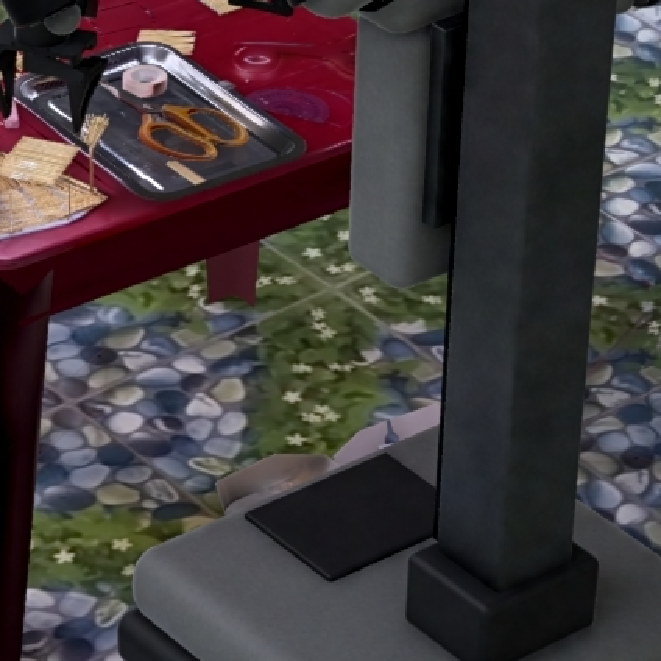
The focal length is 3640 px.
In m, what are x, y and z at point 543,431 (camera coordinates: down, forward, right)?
(0.099, 3.582, 0.210)

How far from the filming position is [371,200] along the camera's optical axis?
11.643 feet

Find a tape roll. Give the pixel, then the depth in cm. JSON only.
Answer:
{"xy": [156, 80], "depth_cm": 401.5}

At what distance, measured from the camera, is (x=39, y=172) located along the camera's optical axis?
3.837 meters

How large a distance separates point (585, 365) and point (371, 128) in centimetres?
31.9

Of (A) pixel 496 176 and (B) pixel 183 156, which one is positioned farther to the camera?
(B) pixel 183 156

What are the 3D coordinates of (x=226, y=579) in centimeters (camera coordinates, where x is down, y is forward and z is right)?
(26.0, 380.5, -10.8)

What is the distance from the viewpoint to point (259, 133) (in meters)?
3.945

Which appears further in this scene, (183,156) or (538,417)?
(183,156)

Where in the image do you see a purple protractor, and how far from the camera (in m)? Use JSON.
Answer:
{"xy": [276, 102], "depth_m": 4.014}

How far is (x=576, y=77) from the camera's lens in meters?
3.378

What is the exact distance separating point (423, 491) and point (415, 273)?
0.440m

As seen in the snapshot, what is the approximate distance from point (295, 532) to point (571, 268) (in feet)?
1.748

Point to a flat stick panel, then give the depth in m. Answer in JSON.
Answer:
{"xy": [31, 166], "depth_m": 3.846}

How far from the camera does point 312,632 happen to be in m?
3.732

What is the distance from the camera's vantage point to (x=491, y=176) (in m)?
3.440

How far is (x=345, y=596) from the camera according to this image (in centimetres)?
378.6

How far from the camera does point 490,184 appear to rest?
11.306 feet

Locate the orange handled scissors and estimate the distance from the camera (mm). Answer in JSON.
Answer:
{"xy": [240, 131], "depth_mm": 3919}

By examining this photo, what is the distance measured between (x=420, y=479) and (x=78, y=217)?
1.597 ft

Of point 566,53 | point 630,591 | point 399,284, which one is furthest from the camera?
point 630,591
